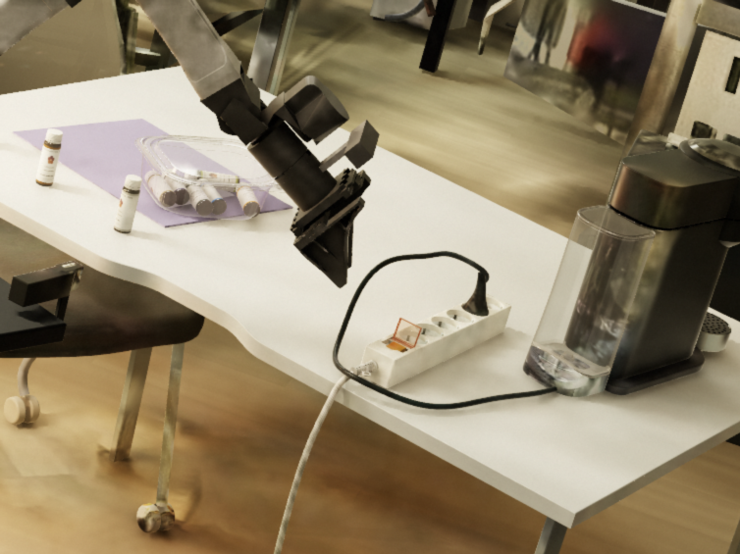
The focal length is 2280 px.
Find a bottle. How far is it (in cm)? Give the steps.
Pixel: (45, 163)
Opposite edges: (43, 186), (52, 143)
Apparent size = √((52 − 43)² + (186 − 143)²) = 44 px
Physical size ≈ 6.4 cm
Distance from the camera = focal length × physical size / apparent size = 2280 × 6.4 / 44 = 331.6 cm
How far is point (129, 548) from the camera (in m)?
3.791
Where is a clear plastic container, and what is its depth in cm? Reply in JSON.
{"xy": [233, 172], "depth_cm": 319.1}
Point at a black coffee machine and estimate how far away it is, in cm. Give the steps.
Pixel: (697, 232)
Opposite edges: (604, 390), (726, 141)
Apparent size = √((726 − 604)² + (390 − 141)²) = 277 px
Physical size ≈ 37.8 cm
Distance from the camera = focal length × physical size / apparent size = 2280 × 37.8 / 277 = 311.1 cm
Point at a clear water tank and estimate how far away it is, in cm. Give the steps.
Pixel: (589, 316)
Opposite edges: (568, 365), (620, 216)
Apparent size = √((620 − 568)² + (365 − 216)²) = 158 px
Physical size ≈ 20.5 cm
Distance from the camera = focal length × physical size / apparent size = 2280 × 20.5 / 158 = 295.8 cm
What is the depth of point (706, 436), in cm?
298.4
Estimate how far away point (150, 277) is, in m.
2.966
